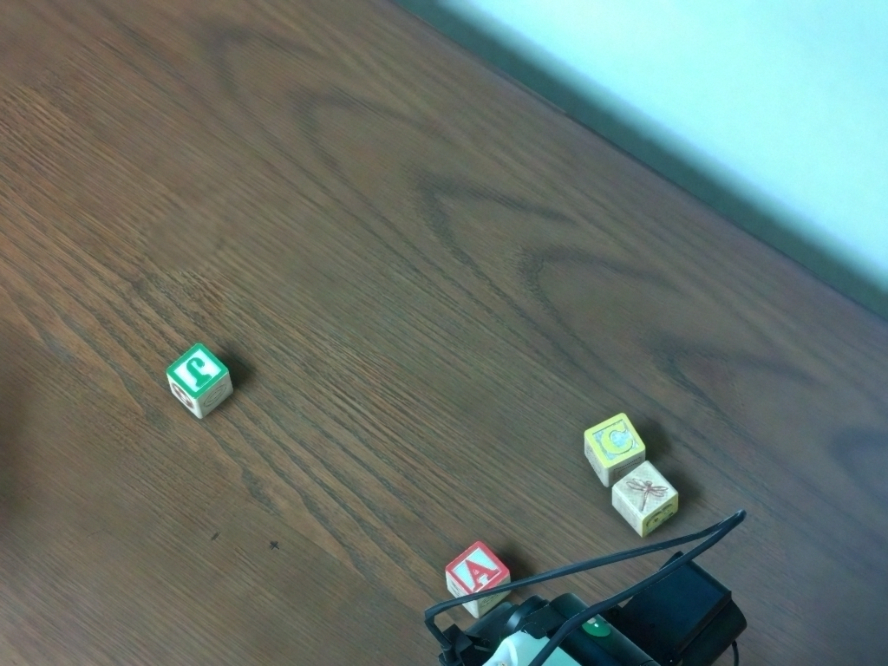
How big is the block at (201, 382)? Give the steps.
True span ~ 4.2 cm
Endpoints: (178, 359), (221, 402)
Span in pixels = sqrt((221 - 178)**2 + (402 - 359)**2) = 61 px
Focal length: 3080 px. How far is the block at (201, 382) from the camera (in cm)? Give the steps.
Distance from the camera = focal length * true span / span in pixels = 3080 * 4.2 / 61 = 212.1 cm
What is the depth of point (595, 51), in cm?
216.0
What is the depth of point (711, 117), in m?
2.12
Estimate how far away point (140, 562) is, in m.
1.96
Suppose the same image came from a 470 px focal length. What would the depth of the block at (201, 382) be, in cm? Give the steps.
Distance from the camera = focal length * true span / span in pixels = 470 * 4.2 / 61 = 32.4 cm
